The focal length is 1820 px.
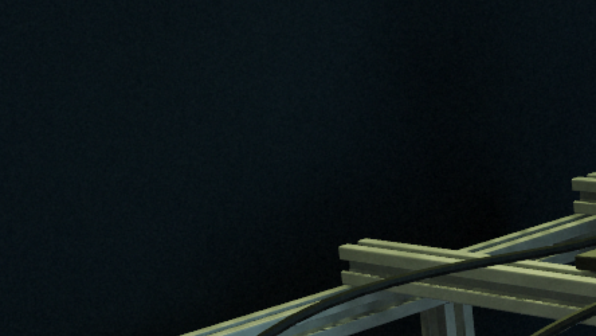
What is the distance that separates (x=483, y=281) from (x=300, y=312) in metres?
0.220

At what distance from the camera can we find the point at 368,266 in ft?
3.009

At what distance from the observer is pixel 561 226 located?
3.297 ft

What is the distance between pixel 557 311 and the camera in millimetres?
812

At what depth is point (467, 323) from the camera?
95.7 centimetres

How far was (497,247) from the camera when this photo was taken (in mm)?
970

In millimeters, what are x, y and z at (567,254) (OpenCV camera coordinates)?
(148, 48, 1002)

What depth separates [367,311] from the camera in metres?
0.919

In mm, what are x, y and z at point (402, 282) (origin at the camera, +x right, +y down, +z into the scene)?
(38, 42, 674)

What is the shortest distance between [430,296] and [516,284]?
0.059 metres

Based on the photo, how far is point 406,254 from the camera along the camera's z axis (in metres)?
0.887

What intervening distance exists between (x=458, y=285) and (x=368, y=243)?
72 mm

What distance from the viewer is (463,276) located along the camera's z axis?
0.855 metres

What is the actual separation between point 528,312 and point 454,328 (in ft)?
0.417

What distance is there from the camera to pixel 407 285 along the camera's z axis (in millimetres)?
887

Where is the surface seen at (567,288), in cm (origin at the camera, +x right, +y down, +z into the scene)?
(11.9, 5.3, 80.5)
